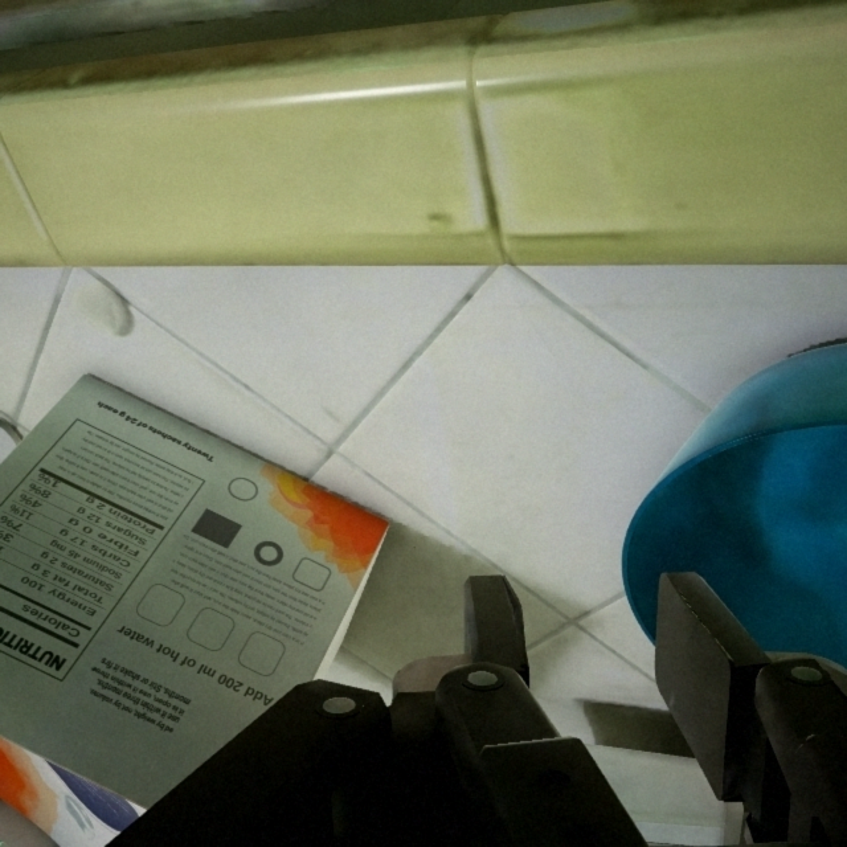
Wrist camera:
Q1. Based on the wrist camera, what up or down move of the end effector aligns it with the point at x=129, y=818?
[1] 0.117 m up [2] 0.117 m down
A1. 2

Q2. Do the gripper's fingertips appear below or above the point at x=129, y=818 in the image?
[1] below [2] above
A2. 2

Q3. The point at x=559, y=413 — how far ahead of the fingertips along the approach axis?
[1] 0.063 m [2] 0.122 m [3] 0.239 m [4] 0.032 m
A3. 2

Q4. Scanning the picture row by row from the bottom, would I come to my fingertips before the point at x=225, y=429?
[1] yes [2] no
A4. 1

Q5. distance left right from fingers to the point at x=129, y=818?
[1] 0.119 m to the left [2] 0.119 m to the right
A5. 1

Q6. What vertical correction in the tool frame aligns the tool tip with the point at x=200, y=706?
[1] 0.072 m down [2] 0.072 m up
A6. 1

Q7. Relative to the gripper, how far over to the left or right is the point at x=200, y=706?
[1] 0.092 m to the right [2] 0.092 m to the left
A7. 2

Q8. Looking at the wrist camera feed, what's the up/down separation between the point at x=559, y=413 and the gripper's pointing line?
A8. 0.014 m up

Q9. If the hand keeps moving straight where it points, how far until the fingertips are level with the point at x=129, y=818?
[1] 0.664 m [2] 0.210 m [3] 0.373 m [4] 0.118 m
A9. 4

